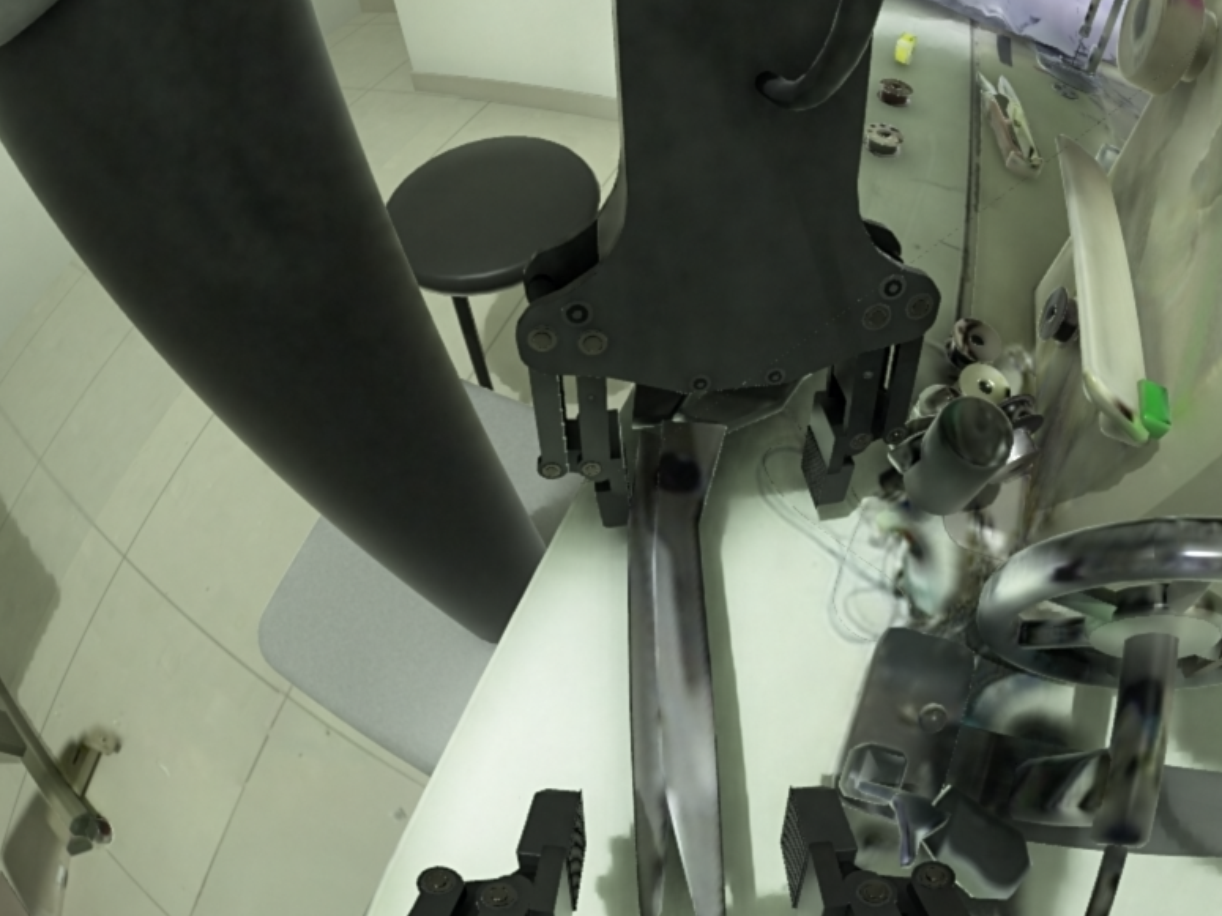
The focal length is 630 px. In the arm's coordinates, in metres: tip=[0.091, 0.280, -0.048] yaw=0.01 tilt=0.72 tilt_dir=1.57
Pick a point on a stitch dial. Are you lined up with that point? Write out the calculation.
Stitch dial: at (1151, 8)
Where the gripper would land if it went straight down: (682, 809)
Offset right in the image: about 0.134 m
Offset up in the image: about 0.166 m
Image right, in the arm's axes = (cos(yaw), sin(yaw)) = (cos(0.01), sin(0.01)) = (1.000, 0.010)
Image up, in the arm's axes = (-sin(yaw), cos(yaw)) = (-0.010, 1.000)
Move = offset right * image right + offset up * image up = 0.134 * (1.000, 0.010) + 0.166 * (-0.010, 1.000) = (0.132, 0.167) m
Target = tip + move = (0.091, 0.280) + (0.132, 0.167) = (0.223, 0.447) m
Distance to move = sqrt(0.132^2 + 0.167^2) = 0.213 m
Lined up (within 0.02 m)? 0.213 >= 0.02, so no
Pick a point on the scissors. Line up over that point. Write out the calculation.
Scissors: at (664, 587)
Where the gripper would land if it went straight down: (682, 809)
Offset right in the image: about -0.003 m
Offset up in the image: about 0.055 m
Image right, in the arm's axes = (cos(yaw), sin(yaw)) = (cos(0.01), sin(0.01)) = (1.000, 0.010)
Image up, in the arm's axes = (-sin(yaw), cos(yaw)) = (-0.010, 1.000)
Move = offset right * image right + offset up * image up = -0.003 * (1.000, 0.010) + 0.055 * (-0.010, 1.000) = (-0.004, 0.055) m
Target = tip + move = (0.091, 0.280) + (-0.004, 0.055) = (0.087, 0.335) m
Distance to move = sqrt((-0.004)^2 + 0.055^2) = 0.055 m
Lined up before moving (within 0.02 m)? 0.055 >= 0.02, so no
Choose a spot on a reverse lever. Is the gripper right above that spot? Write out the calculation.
Reverse lever: at (1102, 317)
Where the gripper would land if it went straight down: (682, 809)
Offset right in the image: about 0.098 m
Offset up in the image: about 0.093 m
Image right, in the arm's axes = (cos(yaw), sin(yaw)) = (cos(0.01), sin(0.01)) = (1.000, 0.010)
Image up, in the arm's axes = (-sin(yaw), cos(yaw)) = (-0.010, 1.000)
Move = offset right * image right + offset up * image up = 0.098 * (1.000, 0.010) + 0.093 * (-0.010, 1.000) = (0.097, 0.094) m
Target = tip + move = (0.091, 0.280) + (0.097, 0.094) = (0.188, 0.374) m
Distance to move = sqrt(0.097^2 + 0.094^2) = 0.135 m
Lined up (within 0.02 m)? 0.135 >= 0.02, so no
